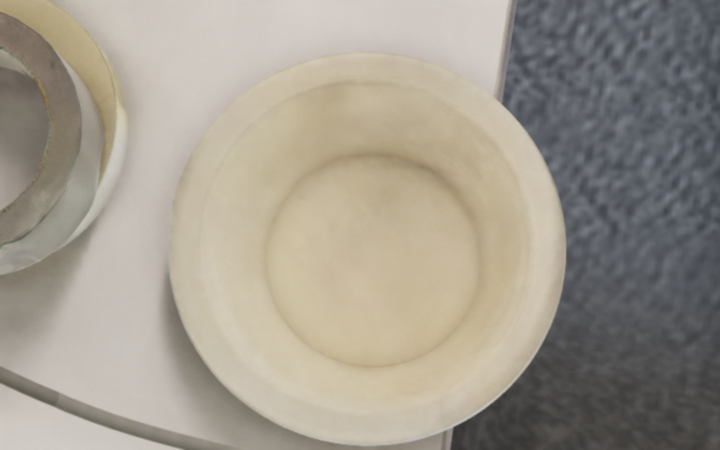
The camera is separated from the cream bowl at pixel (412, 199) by 1038 millimetres.
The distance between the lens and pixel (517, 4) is 1805 millimetres.
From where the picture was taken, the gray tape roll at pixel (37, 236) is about 987 millimetres away.
